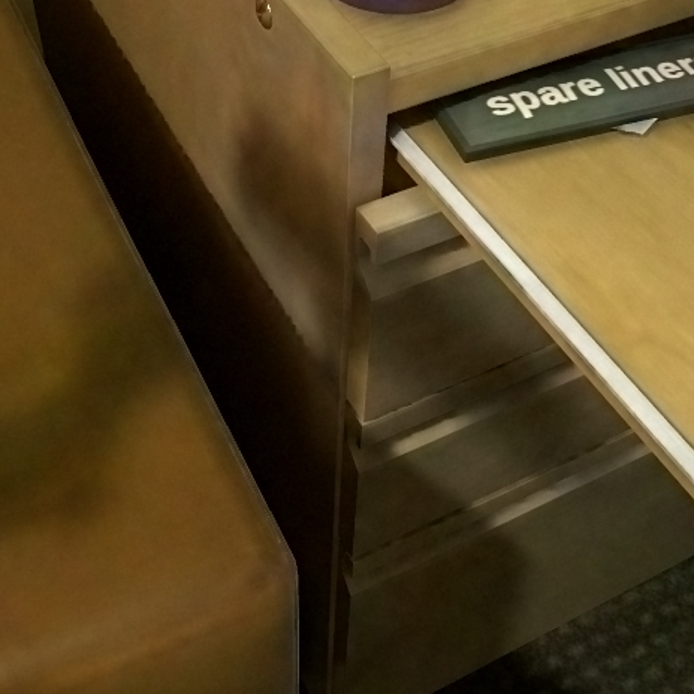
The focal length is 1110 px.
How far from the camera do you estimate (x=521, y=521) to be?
782mm

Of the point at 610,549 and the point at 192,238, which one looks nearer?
the point at 192,238

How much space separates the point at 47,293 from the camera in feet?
1.33

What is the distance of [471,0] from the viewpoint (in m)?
0.48

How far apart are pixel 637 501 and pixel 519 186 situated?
18.93 inches

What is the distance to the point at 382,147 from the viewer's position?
1.551ft

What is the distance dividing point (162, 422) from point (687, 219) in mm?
228

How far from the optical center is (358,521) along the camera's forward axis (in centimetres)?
66.2

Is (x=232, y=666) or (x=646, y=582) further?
(x=646, y=582)

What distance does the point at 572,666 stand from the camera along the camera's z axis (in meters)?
1.07

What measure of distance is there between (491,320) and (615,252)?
0.14 metres

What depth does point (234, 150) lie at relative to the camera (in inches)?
23.75

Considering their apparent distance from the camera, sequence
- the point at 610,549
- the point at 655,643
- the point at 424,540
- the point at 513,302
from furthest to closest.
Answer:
the point at 655,643, the point at 610,549, the point at 424,540, the point at 513,302

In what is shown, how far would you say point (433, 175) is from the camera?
0.46m

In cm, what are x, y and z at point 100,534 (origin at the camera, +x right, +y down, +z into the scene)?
(-7.6, 5.8, 34.0)

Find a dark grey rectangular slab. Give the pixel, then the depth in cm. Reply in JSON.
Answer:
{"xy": [555, 108], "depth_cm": 48.2}

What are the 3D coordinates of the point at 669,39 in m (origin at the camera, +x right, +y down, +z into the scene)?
(0.152, -0.145, 0.523)

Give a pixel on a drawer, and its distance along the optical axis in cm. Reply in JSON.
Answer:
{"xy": [627, 515], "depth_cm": 88.3}

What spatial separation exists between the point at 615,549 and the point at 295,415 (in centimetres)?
37.9
